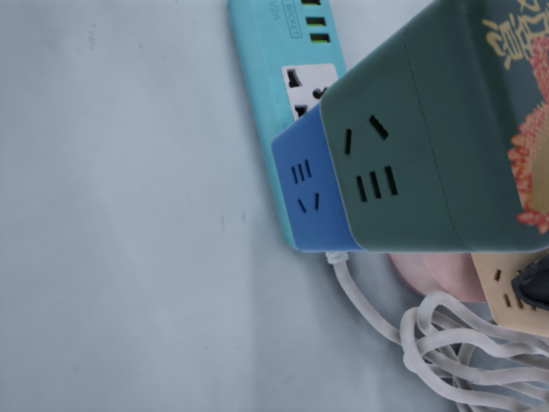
<question>Say which is nearer to the lens: the white bundled cable @ (436, 338) or the point at (428, 102). Reply in plain English.</question>
<answer>Depth-wise, of the white bundled cable @ (436, 338) and the point at (428, 102), the nearer is the point at (428, 102).</answer>
<question>the white power cord @ (358, 299) further from lens than the point at (386, 227)</question>
<answer>Yes</answer>
<question>What's the camera's distance to the point at (415, 369)? A rough figure will do. Reply in plain English.</question>
<answer>The distance between the lens and the point at (415, 369) is 20 cm.</answer>
<question>How far do you reckon the point at (428, 102) is from the point at (24, 89)? A rough figure will do. Reply in plain English.</question>
<answer>Measured point to point, the point at (428, 102) and the point at (24, 89) are 18 cm apart.</answer>
<question>Is it more than 42 cm from the camera to the point at (373, 18)?</question>
<answer>No</answer>
<question>Camera distance of the point at (265, 93)? A rough figure will do. Reply in plain English.</question>
<answer>The point at (265, 93) lies at roughly 19 cm from the camera.</answer>
<question>How far is the point at (411, 396) from where the picture was taken? A rough figure will do. Reply in plain English.</question>
<answer>The depth of the point at (411, 396) is 23 cm.</answer>
<question>How far do you reckon the white power cord @ (358, 299) is from the white bundled cable @ (436, 338)? A rough figure will do. Reply in plain English.</question>
<answer>The direct distance between the white power cord @ (358, 299) and the white bundled cable @ (436, 338) works out to 5 cm.</answer>
